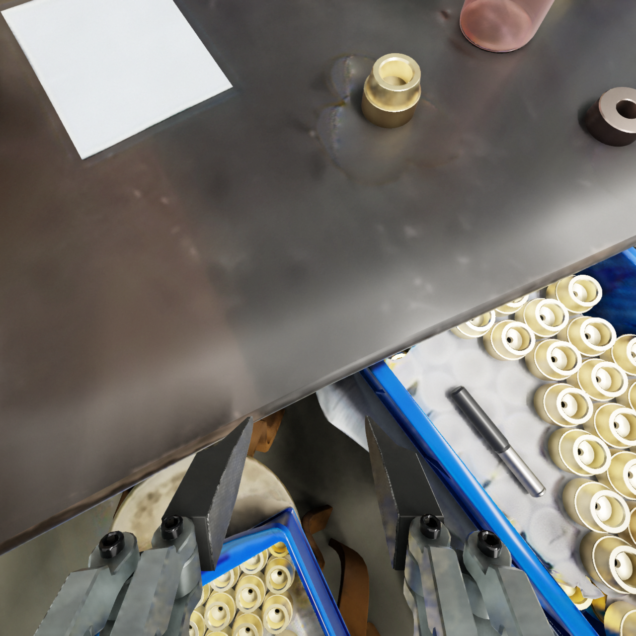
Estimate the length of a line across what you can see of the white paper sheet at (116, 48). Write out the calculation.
True size ≈ 12.4 cm
Edges: (44, 89), (181, 13)
Size in the image = √((181 − 44)² + (89 − 13)²) = 157 px
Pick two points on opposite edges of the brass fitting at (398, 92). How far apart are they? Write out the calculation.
True size ≈ 4.0 cm
Edges: (365, 81), (418, 99)
Size in the image = √((418 − 365)² + (99 − 81)²) = 56 px
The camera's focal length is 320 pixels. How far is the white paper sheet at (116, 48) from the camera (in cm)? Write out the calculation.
Distance = focal length × true size / size in the image = 320 × 12.4 / 157 = 25.3 cm
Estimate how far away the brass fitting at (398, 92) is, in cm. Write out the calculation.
Distance = focal length × true size / size in the image = 320 × 4.0 / 56 = 22.9 cm
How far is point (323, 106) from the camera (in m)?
0.239
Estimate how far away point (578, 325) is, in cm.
30.5
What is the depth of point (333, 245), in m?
0.211
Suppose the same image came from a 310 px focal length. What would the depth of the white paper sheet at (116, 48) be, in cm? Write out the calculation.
Distance = focal length × true size / size in the image = 310 × 12.4 / 157 = 24.5 cm
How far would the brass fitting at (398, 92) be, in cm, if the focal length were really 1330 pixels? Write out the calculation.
Distance = focal length × true size / size in the image = 1330 × 4.0 / 56 = 95.0 cm
